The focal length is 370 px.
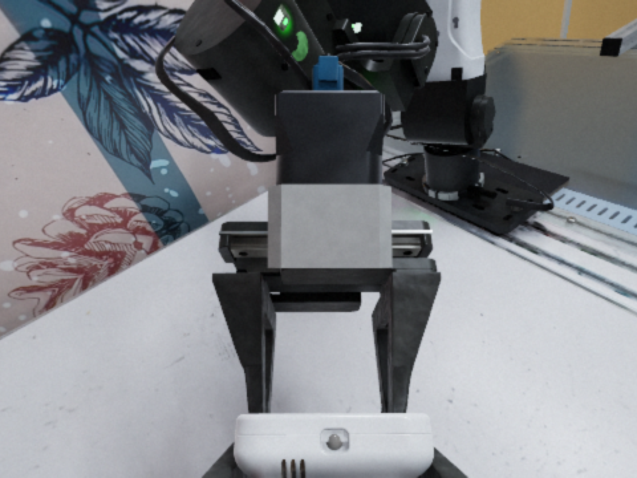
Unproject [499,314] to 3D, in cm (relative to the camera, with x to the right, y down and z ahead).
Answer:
(16.2, 6.7, 33.2)

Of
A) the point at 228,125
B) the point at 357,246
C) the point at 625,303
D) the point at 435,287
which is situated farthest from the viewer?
the point at 228,125

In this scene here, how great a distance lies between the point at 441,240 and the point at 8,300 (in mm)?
618

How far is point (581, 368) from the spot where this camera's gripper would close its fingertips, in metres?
0.248

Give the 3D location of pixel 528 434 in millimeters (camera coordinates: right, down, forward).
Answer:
(145, 135, 256)

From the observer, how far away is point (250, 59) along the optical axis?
0.521 ft

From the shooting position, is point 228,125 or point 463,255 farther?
point 228,125

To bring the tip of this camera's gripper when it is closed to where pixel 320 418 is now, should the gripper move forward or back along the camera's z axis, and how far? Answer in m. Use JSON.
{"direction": "back", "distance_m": 0.031}

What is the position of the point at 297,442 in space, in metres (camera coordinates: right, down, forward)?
(-0.005, 0.052, 0.095)

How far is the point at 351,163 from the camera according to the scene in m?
0.097

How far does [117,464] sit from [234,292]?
265 mm

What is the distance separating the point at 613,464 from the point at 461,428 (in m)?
0.089

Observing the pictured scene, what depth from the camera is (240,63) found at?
0.159 meters

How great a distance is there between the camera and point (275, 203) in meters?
0.098

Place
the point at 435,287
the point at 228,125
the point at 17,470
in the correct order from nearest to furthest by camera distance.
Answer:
the point at 435,287 < the point at 17,470 < the point at 228,125

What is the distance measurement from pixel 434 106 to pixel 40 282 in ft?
1.973

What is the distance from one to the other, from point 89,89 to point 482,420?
57.0 centimetres

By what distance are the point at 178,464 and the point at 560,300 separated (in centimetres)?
35.4

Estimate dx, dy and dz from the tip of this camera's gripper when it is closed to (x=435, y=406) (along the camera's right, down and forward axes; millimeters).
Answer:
(86, 56, 157)

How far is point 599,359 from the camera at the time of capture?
0.927ft

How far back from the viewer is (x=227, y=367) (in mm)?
362

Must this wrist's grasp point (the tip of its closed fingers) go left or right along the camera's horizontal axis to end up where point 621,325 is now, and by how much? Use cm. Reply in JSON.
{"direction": "right", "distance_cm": 23.8}

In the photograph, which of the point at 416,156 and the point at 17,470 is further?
the point at 416,156

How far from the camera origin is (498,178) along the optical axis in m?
0.473

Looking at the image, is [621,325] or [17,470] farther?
[17,470]

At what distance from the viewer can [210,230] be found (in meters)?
0.563

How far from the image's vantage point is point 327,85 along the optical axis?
0.363 ft
